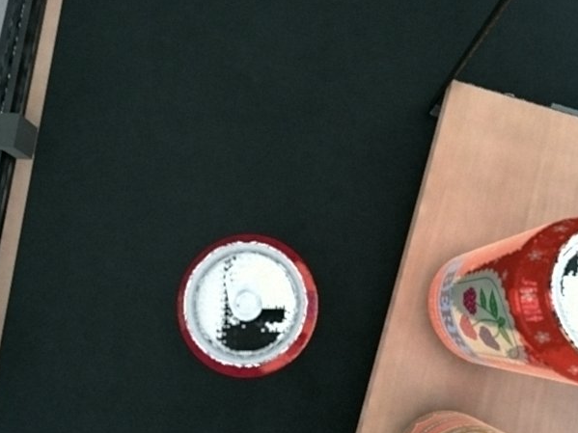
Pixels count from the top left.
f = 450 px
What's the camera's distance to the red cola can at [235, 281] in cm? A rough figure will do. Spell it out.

Twenty centimetres.

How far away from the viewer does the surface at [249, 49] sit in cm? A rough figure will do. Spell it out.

Thirty-six centimetres.

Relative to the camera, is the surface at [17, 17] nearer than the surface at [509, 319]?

No.

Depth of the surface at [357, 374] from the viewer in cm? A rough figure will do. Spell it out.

Thirty-one centimetres.

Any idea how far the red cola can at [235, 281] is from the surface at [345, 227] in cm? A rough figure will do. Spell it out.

Fifteen centimetres.

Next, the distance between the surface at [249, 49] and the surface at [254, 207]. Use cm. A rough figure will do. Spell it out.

Thirteen centimetres.

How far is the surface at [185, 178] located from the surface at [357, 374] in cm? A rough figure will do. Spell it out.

Nineteen centimetres.

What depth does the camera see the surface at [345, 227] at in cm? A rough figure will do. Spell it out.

Thirty-three centimetres.

